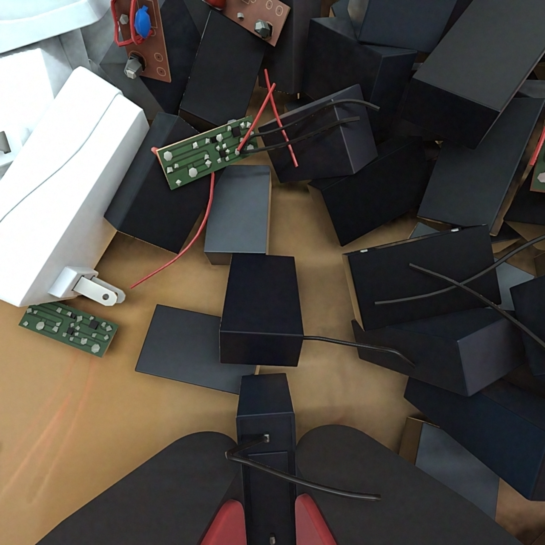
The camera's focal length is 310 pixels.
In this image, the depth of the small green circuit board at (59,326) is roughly 13.9 centimetres.
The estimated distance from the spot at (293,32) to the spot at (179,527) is 18.1 centimetres.
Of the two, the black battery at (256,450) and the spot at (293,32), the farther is the spot at (293,32).
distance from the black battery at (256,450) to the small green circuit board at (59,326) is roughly 10.5 centimetres
